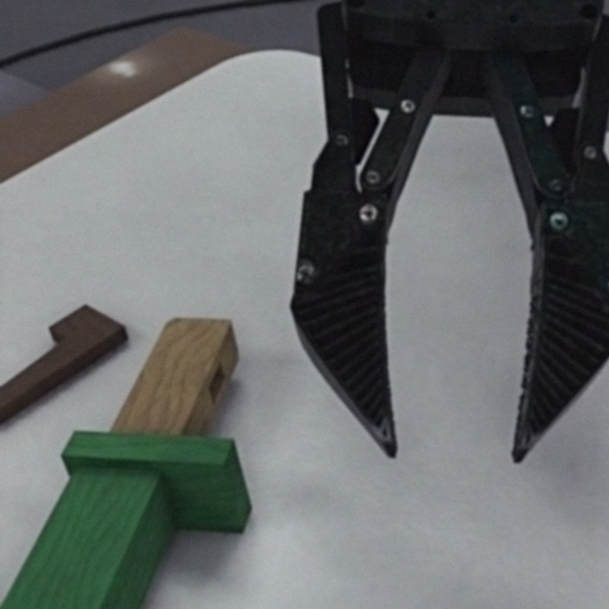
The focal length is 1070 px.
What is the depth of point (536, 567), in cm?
33.9
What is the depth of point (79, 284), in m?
0.485
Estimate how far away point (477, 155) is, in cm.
54.7
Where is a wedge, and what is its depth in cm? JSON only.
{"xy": [92, 340], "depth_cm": 43.7}
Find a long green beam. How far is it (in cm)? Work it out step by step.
Position in the image: (114, 533)
Endpoints: (63, 450), (247, 522)
Apparent size = sqrt((247 - 63)^2 + (522 - 450)^2) = 198 px
Actual size: about 6.4 cm
Distance = focal length * actual size / apparent size = 1070 * 6.4 / 198 = 34.6 cm
